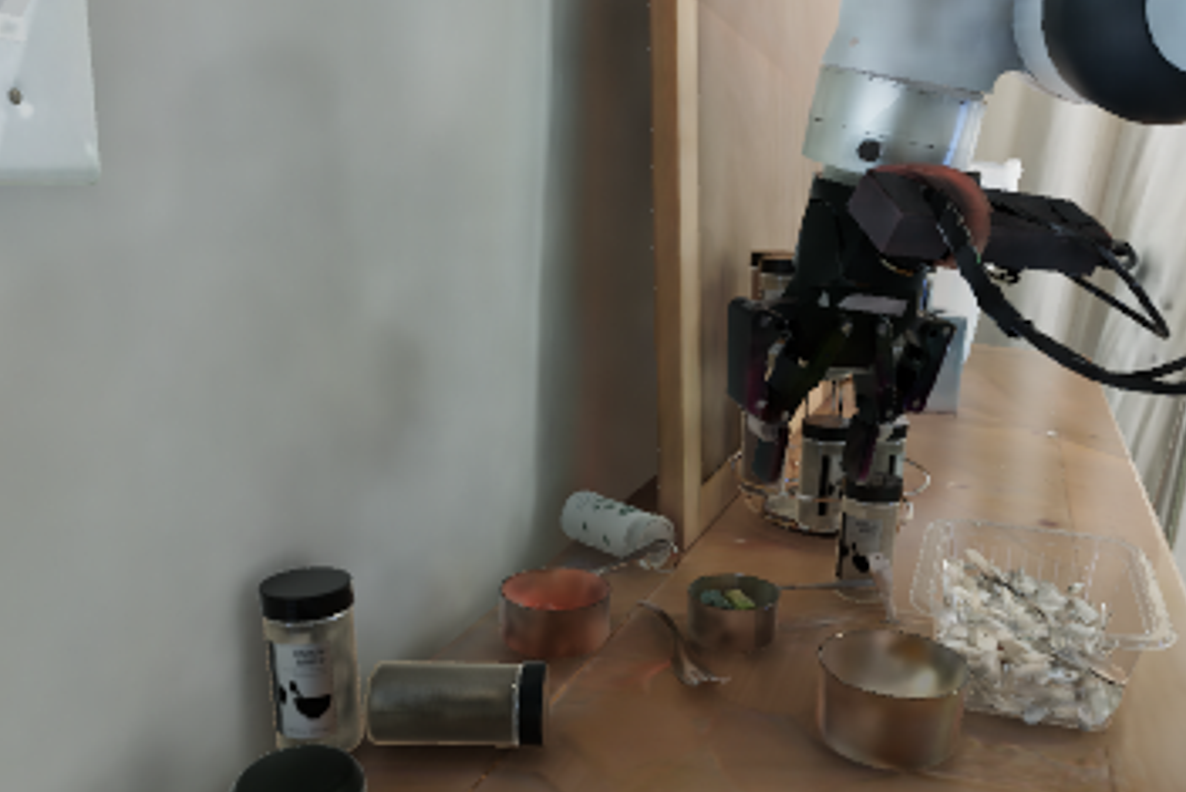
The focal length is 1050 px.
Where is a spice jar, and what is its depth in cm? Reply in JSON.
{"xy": [453, 712], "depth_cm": 53.4}
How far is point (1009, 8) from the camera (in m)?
0.510
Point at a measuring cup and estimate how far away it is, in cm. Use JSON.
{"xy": [722, 621], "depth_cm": 67.2}
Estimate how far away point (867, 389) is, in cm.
61.5
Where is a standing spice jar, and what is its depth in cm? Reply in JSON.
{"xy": [308, 672], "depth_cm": 51.8}
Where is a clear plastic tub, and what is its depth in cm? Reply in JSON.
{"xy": [975, 638], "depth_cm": 59.9}
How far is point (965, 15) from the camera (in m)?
0.498
